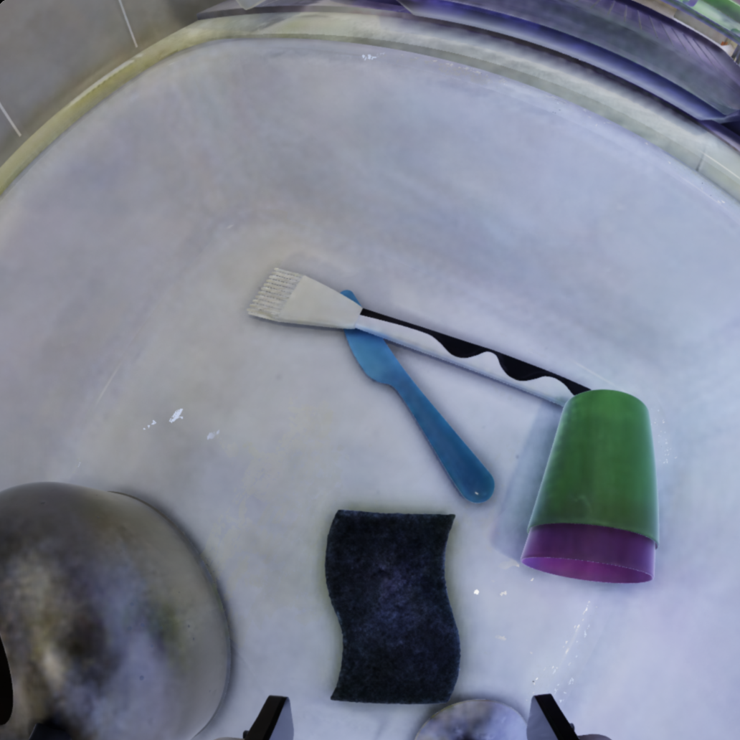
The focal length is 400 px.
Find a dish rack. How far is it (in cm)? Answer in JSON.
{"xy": [561, 2], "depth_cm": 16.4}
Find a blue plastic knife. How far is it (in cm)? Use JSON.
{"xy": [475, 472], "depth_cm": 23.6}
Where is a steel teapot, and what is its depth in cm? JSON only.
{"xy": [39, 672], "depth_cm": 9.1}
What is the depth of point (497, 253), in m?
0.24
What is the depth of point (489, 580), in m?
0.23
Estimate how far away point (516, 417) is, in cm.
25.7
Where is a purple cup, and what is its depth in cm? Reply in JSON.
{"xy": [607, 556], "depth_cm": 15.9}
